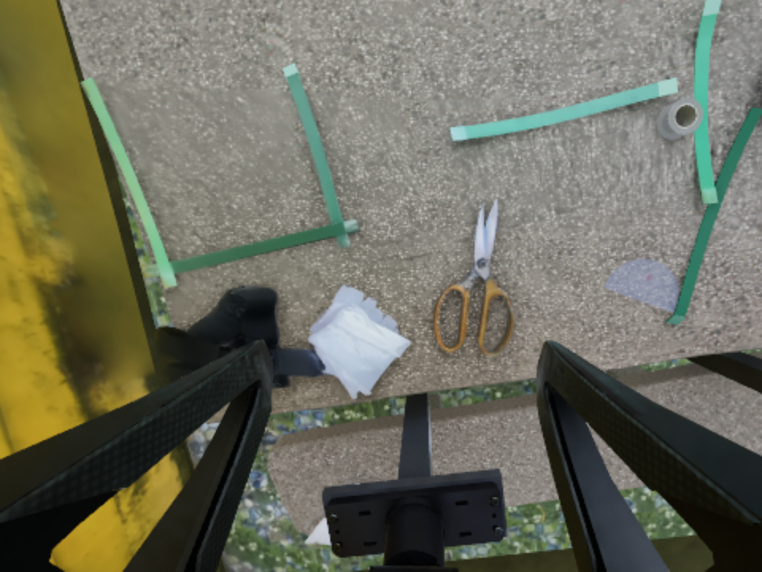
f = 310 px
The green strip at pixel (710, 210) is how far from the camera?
about 39.7 cm
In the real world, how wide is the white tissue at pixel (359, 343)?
about 11.4 cm
